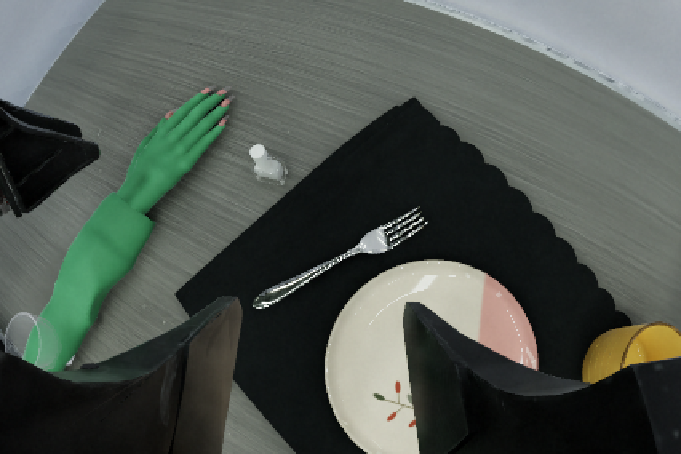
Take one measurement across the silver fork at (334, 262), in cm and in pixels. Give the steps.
Actual span ~ 19.9 cm
Opposite edges: (252, 304), (425, 217)
Span in pixels = sqrt((425 - 252)**2 + (304 - 217)**2) = 194 px
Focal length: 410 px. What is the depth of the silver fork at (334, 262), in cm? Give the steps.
Depth = focal length * actual span / span in pixels = 410 * 19.9 / 194 = 42.1 cm
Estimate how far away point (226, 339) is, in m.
0.13
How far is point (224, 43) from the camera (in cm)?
52.1
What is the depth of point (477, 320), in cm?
39.0
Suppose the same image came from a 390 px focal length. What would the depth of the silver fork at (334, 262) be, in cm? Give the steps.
Depth = focal length * actual span / span in pixels = 390 * 19.9 / 194 = 40.0 cm
